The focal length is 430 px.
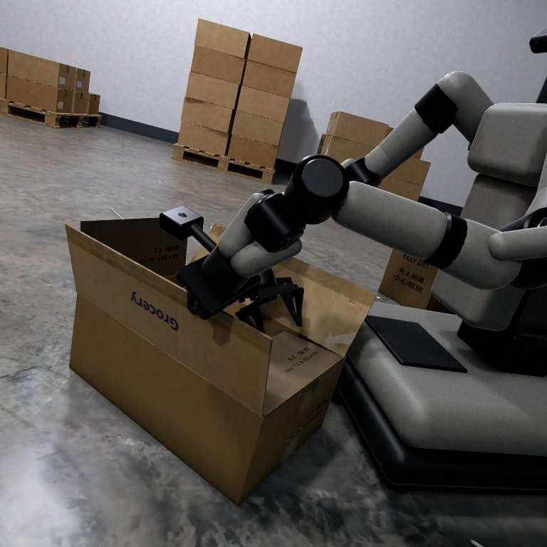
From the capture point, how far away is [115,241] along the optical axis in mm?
863

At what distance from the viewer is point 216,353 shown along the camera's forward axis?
624mm

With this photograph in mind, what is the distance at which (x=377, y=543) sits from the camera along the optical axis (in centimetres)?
67.3

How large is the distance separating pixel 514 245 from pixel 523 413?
0.439 metres

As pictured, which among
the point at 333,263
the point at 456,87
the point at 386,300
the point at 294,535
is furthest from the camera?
the point at 333,263

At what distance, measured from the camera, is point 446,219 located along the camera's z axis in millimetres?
484

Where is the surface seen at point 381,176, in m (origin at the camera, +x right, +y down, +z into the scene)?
(0.249, -0.223, 0.998)

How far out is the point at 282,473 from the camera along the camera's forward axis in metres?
0.756

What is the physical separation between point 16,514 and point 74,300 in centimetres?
64.5

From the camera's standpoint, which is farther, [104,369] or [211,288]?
[104,369]

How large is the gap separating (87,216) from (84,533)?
1486 mm

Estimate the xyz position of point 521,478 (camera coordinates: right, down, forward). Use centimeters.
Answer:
(43.9, 36.3, 76.6)

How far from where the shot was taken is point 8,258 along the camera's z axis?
127.7 centimetres

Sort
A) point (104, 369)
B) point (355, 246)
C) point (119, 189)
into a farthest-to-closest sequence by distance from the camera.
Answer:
point (355, 246)
point (119, 189)
point (104, 369)

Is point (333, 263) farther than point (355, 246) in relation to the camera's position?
No

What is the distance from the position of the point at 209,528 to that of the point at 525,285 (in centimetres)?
54.3

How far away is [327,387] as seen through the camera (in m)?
0.827

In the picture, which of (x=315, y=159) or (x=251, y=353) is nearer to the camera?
(x=315, y=159)

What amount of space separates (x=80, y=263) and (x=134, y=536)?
44.6cm

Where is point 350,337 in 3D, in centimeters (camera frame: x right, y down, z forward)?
(15.4, 12.9, 86.2)

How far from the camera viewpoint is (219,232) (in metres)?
1.069

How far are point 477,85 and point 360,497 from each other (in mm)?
826

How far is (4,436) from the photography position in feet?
2.240
